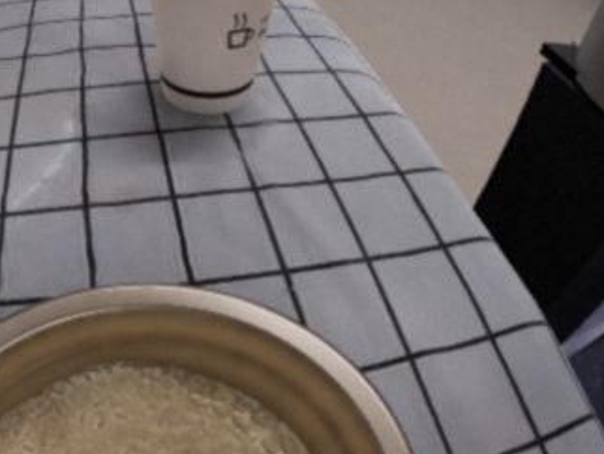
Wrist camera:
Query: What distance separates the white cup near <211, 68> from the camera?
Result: approx. 24.3 centimeters
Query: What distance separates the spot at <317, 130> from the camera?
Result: approx. 27.5 centimeters
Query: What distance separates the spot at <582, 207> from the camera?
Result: approx. 40.1 centimeters
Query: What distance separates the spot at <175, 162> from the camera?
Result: approx. 23.8 centimeters
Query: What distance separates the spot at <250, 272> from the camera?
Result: approx. 20.4 centimeters
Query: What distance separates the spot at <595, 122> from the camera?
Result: approx. 37.3 centimeters
